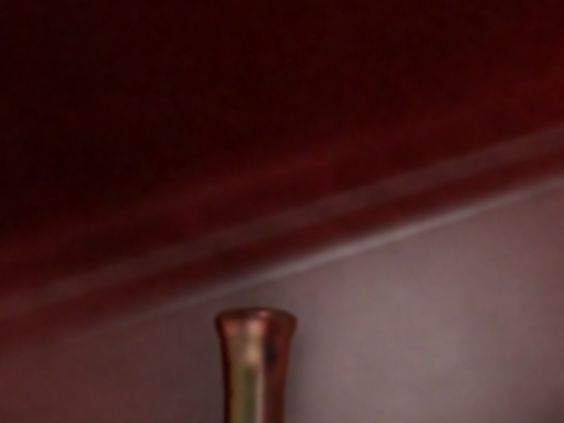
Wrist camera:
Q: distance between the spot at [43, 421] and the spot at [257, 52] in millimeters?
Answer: 47 millimeters
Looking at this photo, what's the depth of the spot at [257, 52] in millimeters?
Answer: 108 millimeters
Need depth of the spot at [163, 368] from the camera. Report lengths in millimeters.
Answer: 123 millimeters
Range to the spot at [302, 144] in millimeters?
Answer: 121 millimeters
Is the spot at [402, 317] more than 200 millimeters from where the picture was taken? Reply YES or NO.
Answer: NO
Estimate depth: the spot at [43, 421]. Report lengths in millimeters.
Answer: 119 millimeters
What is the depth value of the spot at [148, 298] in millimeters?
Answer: 125 millimeters
